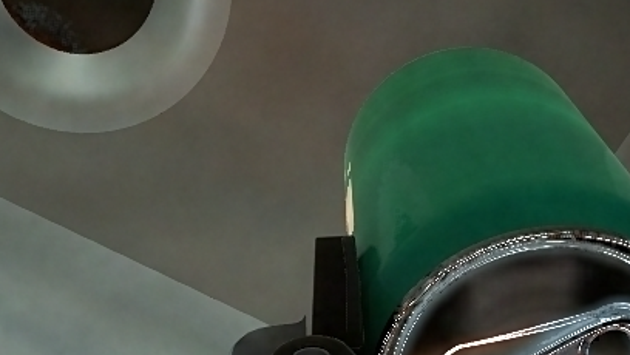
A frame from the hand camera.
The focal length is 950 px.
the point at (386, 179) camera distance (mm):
171
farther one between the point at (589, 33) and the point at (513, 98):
point at (589, 33)
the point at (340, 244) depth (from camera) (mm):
159
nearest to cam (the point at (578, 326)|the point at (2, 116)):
point at (578, 326)
